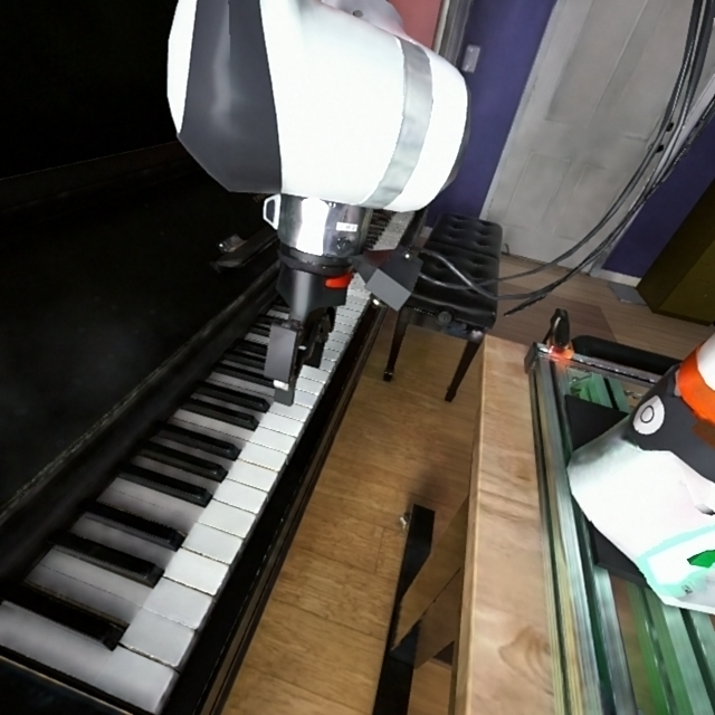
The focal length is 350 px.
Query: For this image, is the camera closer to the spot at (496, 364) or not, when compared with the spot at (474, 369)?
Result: Yep.
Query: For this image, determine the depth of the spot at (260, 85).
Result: 16.2 centimetres.
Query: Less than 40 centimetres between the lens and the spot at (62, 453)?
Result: Yep.
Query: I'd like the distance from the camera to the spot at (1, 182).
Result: 27.6 centimetres.
